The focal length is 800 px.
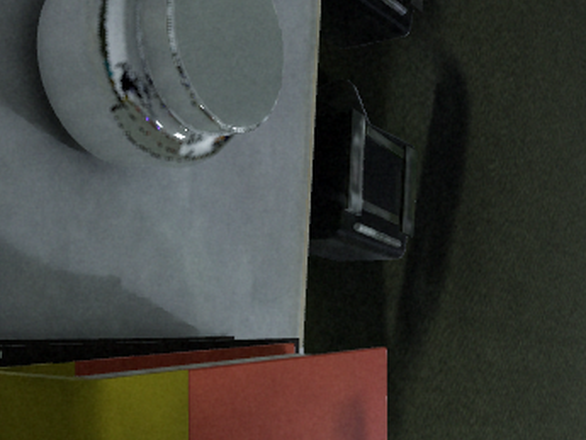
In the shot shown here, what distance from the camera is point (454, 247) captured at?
179.5 cm

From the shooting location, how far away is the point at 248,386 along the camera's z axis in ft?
0.706

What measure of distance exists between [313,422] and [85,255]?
10.6cm

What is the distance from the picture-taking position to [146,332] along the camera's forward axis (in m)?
0.314

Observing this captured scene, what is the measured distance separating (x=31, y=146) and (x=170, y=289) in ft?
0.285

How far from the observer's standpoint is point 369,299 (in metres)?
1.439

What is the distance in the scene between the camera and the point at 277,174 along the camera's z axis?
15.77 inches

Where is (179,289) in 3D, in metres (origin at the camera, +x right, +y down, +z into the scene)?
(-0.048, 0.030, 0.332)

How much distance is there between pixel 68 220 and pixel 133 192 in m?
0.036

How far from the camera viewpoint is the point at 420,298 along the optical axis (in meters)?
1.627

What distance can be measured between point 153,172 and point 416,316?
1338mm

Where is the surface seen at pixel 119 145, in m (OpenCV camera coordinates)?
(-0.059, -0.025, 0.271)

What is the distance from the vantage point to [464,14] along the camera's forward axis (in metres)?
1.915

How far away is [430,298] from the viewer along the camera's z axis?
5.479 ft
